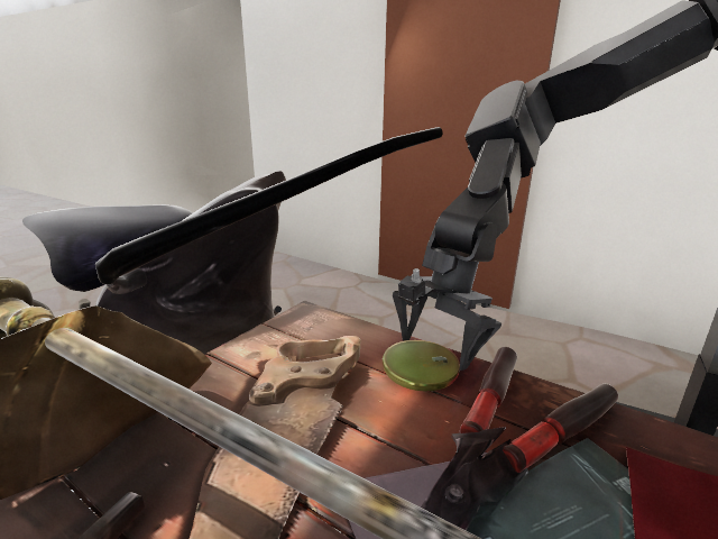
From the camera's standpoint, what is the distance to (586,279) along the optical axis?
2.178m

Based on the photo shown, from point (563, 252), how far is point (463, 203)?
6.121 feet

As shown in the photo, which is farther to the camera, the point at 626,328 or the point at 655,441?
the point at 626,328

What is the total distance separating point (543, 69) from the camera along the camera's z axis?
1.970 m

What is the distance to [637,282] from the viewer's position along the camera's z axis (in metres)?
2.052

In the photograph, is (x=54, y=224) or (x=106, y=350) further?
(x=54, y=224)

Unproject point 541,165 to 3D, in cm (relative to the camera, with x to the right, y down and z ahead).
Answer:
(91.9, -52.3, 213.4)

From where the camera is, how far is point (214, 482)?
397 millimetres

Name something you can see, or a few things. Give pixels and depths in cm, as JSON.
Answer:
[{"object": "garden shears", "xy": [450, 494], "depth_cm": 35.1}, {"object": "grass trimmer", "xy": [46, 422], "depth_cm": 40.7}, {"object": "rusty hand saw", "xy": [300, 385], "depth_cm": 51.8}]

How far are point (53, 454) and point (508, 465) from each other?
43.0cm

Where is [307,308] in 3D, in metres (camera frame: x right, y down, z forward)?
(-0.091, 0.069, 0.758)

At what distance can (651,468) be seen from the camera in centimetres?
42.8

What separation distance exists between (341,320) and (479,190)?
0.310 m

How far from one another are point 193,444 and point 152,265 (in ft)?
1.612

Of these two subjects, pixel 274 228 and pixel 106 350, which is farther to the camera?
pixel 274 228

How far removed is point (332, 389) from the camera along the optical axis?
512 millimetres

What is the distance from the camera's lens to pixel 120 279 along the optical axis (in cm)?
75.2

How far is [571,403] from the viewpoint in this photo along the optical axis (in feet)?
1.550
